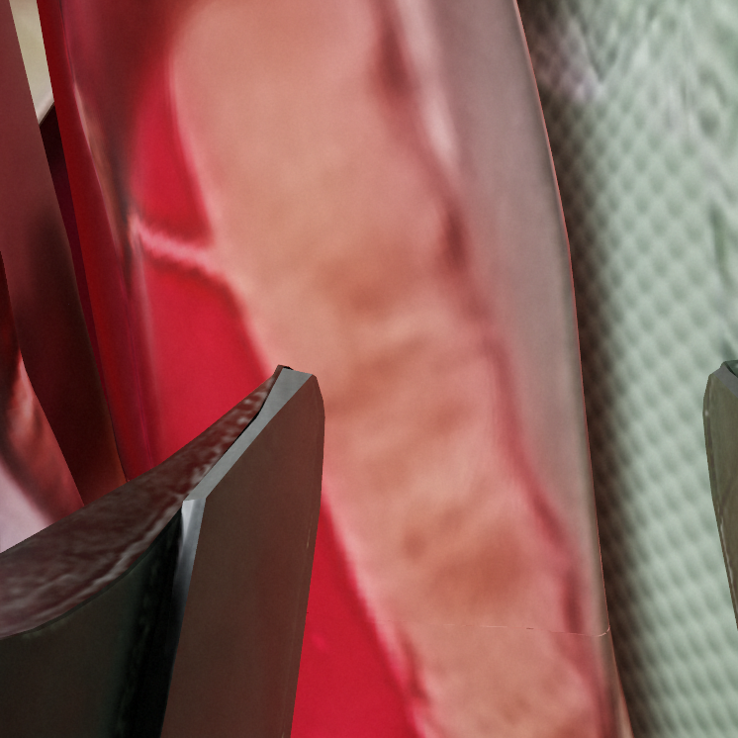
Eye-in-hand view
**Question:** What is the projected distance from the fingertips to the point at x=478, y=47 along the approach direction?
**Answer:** 0.056 m.

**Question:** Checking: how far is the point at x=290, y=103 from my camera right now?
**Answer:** That's 0.178 m.

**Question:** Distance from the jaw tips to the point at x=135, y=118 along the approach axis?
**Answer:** 0.070 m forward.

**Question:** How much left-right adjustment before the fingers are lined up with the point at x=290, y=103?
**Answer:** Estimate: 0.035 m left.

